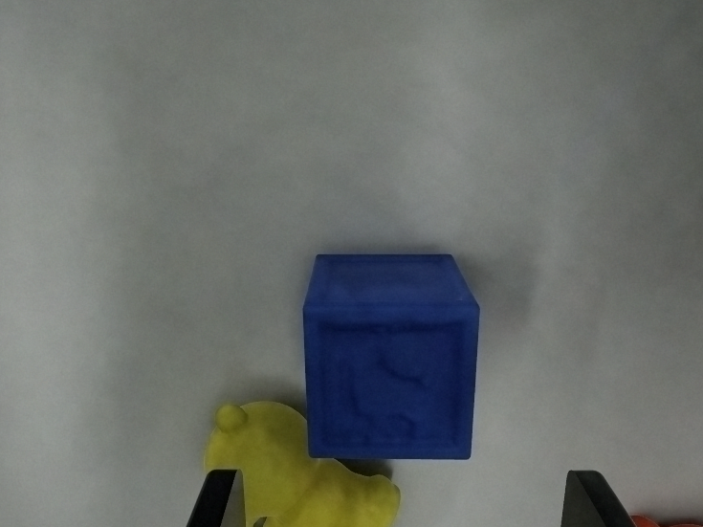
farther item, the blue block located at 406,384 vs the surface at 635,347: the surface at 635,347
nearest pick (the surface at 665,68, the surface at 550,515): the surface at 665,68
Euclidean the blue block located at 406,384–the surface at 560,200: 9 centimeters
direct distance the surface at 635,347–the surface at 418,139: 12 centimeters
the surface at 182,124 depth: 21 centimeters
